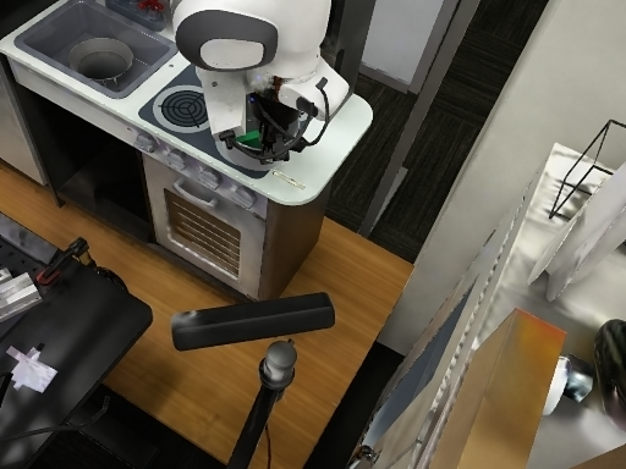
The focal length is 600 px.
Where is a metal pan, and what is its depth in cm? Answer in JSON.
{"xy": [100, 64], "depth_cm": 120.7}
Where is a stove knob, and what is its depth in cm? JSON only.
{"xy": [147, 139], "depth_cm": 107.6}
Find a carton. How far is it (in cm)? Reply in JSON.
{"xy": [504, 401], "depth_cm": 51.3}
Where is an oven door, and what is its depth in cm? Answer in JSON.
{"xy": [226, 255], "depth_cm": 129.1}
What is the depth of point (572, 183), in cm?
80.3
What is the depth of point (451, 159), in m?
2.26
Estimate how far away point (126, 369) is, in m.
1.34
